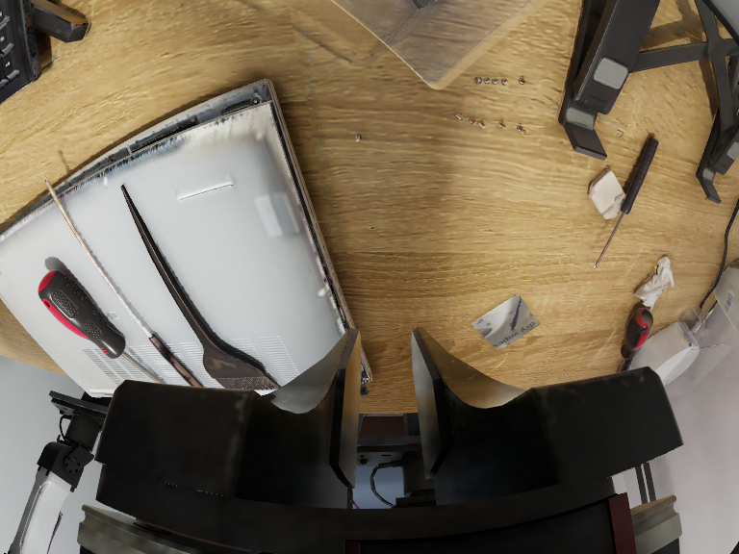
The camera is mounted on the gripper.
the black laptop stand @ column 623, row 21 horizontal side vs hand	right
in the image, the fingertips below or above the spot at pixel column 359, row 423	above
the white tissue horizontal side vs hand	right
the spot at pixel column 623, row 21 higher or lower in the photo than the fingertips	higher
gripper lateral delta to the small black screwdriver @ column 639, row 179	17 centimeters right
